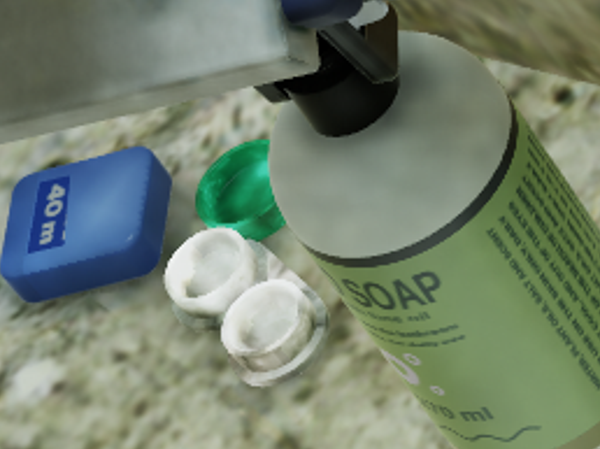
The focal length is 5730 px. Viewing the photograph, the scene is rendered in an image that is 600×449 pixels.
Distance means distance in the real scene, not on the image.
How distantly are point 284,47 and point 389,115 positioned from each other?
0.209 meters

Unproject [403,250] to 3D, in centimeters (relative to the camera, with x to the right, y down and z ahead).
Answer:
(2.7, 0.7, 149.3)

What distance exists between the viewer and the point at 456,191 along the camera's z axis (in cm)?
148.7

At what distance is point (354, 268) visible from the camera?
4.930 ft

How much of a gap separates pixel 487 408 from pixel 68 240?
9.74 inches

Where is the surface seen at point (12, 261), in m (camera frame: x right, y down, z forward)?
(-0.088, 0.011, 1.758)

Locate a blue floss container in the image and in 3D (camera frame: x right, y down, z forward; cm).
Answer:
(89,240), at (-6.4, 0.5, 174.6)

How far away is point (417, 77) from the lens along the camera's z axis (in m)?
1.493

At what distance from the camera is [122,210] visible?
5.733 ft

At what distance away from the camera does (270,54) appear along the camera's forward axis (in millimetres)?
1281

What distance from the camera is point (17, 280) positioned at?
69.14 inches

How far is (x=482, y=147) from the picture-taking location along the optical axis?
1.490 m

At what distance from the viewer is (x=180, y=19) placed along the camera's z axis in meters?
1.290
